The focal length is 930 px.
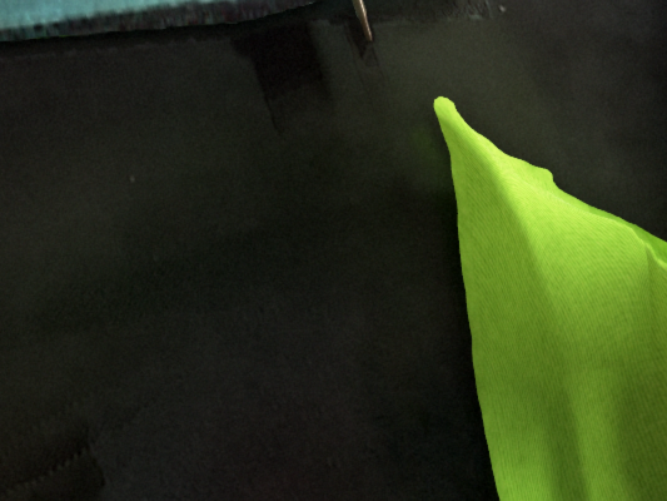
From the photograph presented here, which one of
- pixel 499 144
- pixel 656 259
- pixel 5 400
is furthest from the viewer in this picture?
pixel 499 144

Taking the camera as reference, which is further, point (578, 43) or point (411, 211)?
point (578, 43)

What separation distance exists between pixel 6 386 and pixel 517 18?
0.520ft

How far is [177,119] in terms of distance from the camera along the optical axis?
21.8 centimetres

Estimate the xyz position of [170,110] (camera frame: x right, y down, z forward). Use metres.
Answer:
(-0.038, -0.033, 0.218)

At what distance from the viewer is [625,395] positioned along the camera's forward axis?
21.3cm

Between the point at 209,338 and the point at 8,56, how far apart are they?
3.10 inches

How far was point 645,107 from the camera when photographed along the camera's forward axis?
9.92 inches

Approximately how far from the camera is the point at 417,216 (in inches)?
8.89

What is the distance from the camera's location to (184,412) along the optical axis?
0.653 feet

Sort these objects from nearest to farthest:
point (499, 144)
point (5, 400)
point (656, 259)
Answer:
point (5, 400), point (656, 259), point (499, 144)

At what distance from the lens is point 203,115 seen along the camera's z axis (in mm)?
220

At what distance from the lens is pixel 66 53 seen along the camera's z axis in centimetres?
21.6

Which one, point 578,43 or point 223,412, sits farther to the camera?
point 578,43

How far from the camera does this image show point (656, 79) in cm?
25.6

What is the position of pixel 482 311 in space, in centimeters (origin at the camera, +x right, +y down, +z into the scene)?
(3.5, 1.4, 21.7)

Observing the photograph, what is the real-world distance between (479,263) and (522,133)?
1.66 inches

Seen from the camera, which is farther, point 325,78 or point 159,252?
point 325,78

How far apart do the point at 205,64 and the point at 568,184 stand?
0.317ft

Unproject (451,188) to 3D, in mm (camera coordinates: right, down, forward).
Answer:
(29, -15, 230)

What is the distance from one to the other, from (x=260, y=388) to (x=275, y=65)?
0.08 m

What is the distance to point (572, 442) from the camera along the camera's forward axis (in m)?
0.21

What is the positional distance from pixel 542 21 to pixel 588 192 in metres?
0.05
